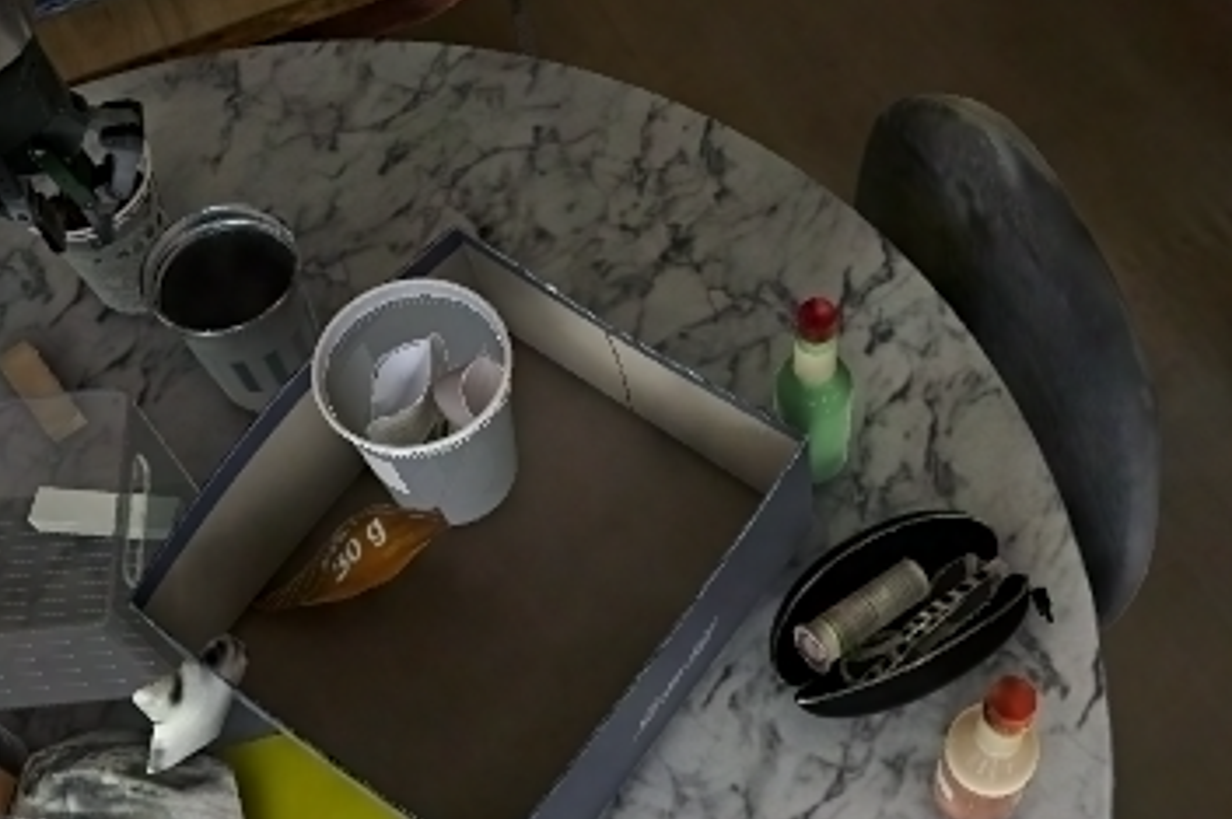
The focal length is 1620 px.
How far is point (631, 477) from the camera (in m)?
1.058
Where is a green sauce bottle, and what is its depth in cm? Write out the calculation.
Location: (824, 397)
Edges: (774, 401), (850, 408)
Size in the image = sqrt((850 - 774)^2 + (408 - 401)^2) = 76 px
Actual size ≈ 4.6 cm
Depth = focal length * actual size / size in the image = 1620 * 4.6 / 76 = 98.1 cm
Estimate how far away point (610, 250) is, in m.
1.144
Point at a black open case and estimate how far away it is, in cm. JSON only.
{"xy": [841, 575], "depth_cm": 99.7}
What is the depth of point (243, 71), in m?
1.228
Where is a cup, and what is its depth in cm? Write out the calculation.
Location: (204, 257)
Edges: (189, 343), (296, 240)
Size in the image = sqrt((296 - 189)^2 + (343 - 240)^2) = 149 px
Actual size ≈ 9.4 cm
Depth = focal length * actual size / size in the image = 1620 * 9.4 / 149 = 102.2 cm
